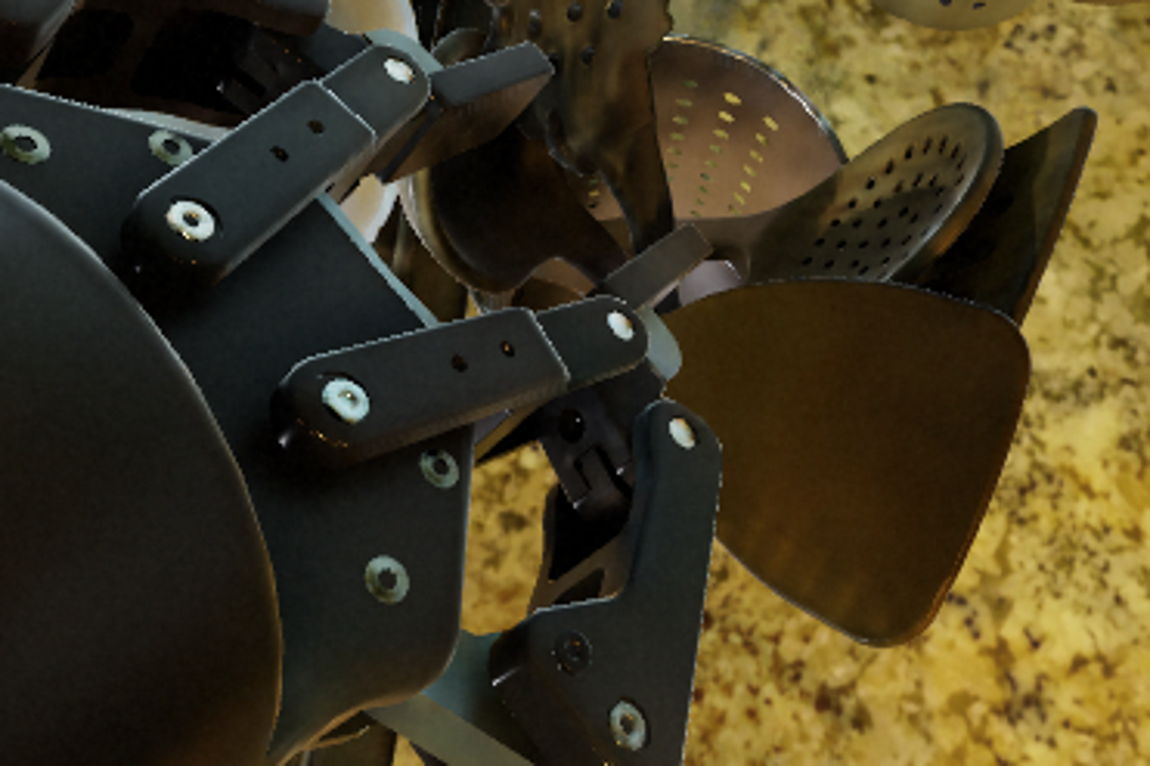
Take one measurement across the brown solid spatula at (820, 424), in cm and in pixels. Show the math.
True size ≈ 7.1 cm
Edge pixels: (766, 588), (869, 279)
Apparent size = √((869 - 766)² + (588 - 279)²) = 326 px
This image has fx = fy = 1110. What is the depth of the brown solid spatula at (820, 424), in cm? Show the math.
Depth = focal length × true size / apparent size = 1110 × 7.1 / 326 = 24.2 cm
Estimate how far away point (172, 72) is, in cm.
17.2
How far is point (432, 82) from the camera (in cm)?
17.8
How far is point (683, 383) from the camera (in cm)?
29.1
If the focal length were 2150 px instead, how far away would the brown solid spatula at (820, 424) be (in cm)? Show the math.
Depth = focal length × true size / apparent size = 2150 × 7.1 / 326 = 46.8 cm
